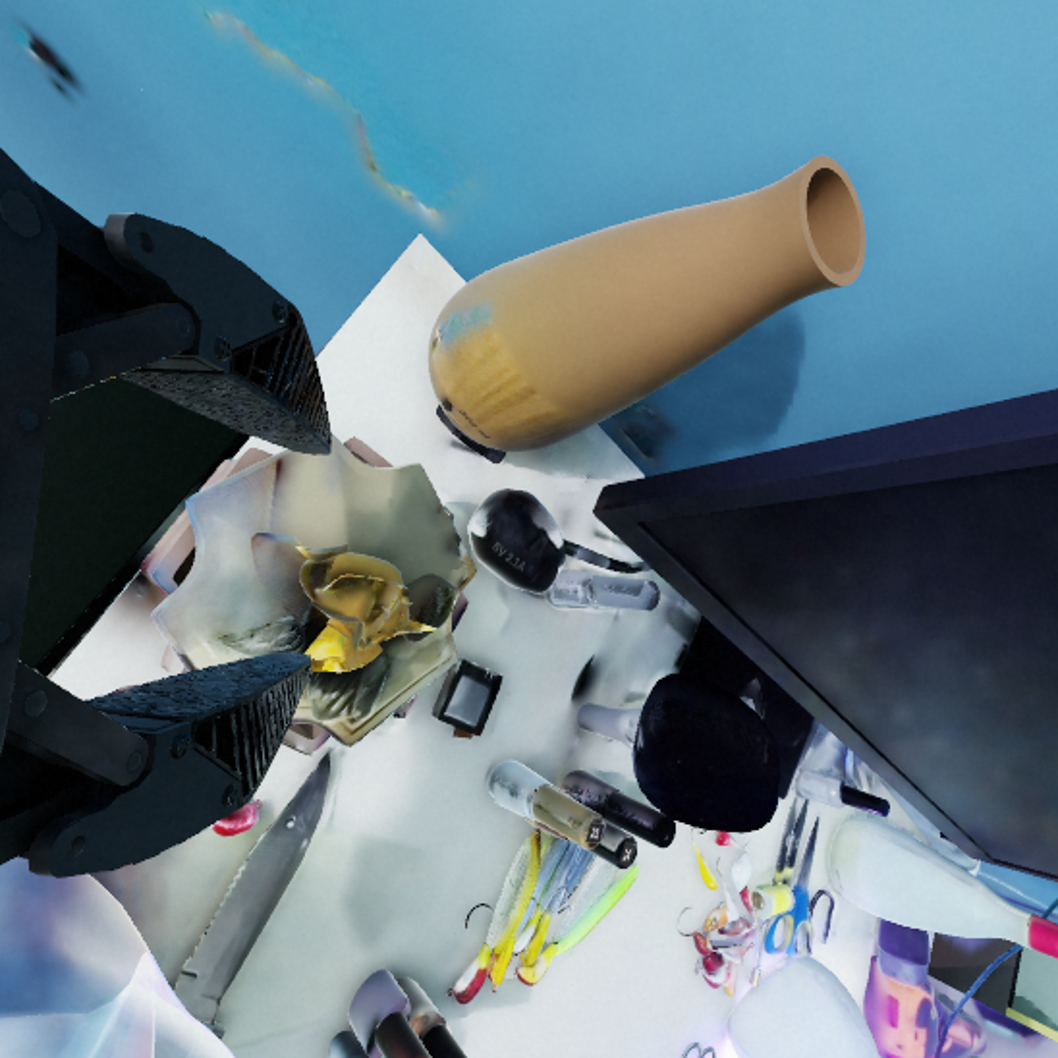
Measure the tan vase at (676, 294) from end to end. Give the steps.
True span ≈ 21.6 cm
Edges: (434, 391), (863, 220)
Span in pixels = √((863 - 434)² + (391 - 220)²) = 462 px
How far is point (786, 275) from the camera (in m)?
0.215
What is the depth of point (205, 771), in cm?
12.6
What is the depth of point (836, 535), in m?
0.269
